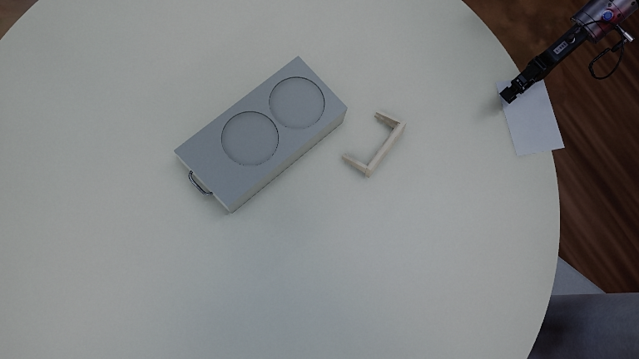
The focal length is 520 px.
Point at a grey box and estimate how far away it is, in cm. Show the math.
Location: (274, 114)
Edges: (235, 103), (287, 167)
Apparent size = √((287 − 235)² + (167 − 103)²) = 82 px
True size ≈ 13.0 cm
Distance = focal length × true size ÷ apparent size = 520 × 13.0 ÷ 82 = 82.4 cm
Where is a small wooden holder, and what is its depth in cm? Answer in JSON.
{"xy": [380, 154], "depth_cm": 83.5}
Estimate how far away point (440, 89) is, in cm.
91.8
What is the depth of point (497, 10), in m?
1.832
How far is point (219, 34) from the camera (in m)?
0.912
